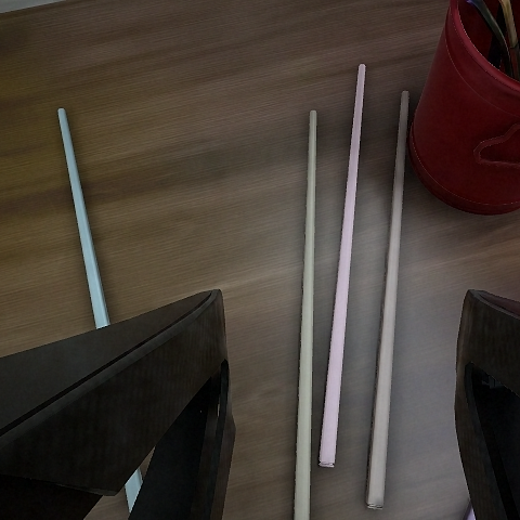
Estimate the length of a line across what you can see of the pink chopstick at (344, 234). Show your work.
Actual span ≈ 23.3 cm
Edge pixels: (326, 466), (358, 66)
Apparent span = √((358 − 326)² + (466 − 66)²) = 401 px
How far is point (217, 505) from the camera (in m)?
0.068
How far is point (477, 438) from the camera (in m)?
0.071
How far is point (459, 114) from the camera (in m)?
0.241
